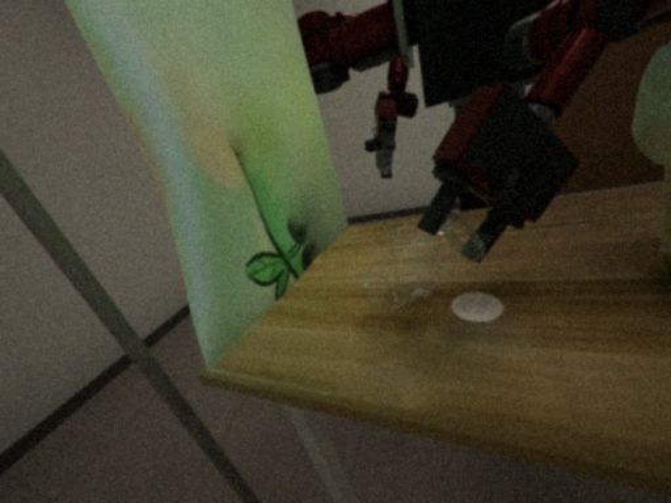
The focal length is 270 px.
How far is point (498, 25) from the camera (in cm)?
55.8
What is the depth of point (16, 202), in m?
0.28
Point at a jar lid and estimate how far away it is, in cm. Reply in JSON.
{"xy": [473, 308], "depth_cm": 37.5}
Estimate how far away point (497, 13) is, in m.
0.55
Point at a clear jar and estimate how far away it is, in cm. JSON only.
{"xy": [423, 273], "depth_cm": 33.0}
